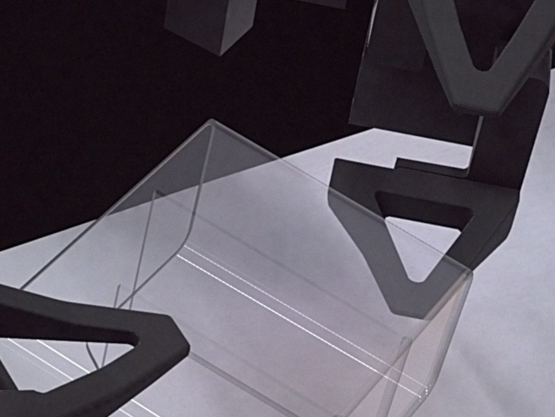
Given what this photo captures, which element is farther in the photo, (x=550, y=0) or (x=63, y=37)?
(x=63, y=37)

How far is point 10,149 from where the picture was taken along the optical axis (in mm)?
2040

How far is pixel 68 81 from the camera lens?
201.7 cm

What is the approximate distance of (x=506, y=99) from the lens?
2.303 ft

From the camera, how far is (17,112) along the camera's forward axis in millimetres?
2020

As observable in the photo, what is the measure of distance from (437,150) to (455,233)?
0.075m

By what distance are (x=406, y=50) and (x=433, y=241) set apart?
28.5 centimetres

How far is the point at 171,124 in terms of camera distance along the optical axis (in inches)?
81.05

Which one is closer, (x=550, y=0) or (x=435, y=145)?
(x=550, y=0)

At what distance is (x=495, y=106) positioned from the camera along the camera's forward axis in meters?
0.699

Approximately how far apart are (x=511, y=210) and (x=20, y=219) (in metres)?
1.314

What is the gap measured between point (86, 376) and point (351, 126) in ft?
4.969

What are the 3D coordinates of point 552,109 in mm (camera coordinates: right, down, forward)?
(137, -49, 1135)

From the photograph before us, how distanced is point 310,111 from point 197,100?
0.396ft

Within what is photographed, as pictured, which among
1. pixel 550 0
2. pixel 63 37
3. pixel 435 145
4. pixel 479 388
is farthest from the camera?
pixel 63 37

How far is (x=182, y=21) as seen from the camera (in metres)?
0.807

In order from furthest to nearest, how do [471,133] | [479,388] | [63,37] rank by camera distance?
[63,37]
[479,388]
[471,133]

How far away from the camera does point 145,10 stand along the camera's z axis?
1995 mm

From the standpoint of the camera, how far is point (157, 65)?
202.5 centimetres

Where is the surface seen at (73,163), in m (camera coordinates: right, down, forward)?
(-0.184, -0.041, 2.058)

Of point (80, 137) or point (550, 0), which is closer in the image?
point (550, 0)

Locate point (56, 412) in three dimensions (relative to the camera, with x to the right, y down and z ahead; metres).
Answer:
(-0.060, 0.055, 0.614)

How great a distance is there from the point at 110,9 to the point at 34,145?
147 mm
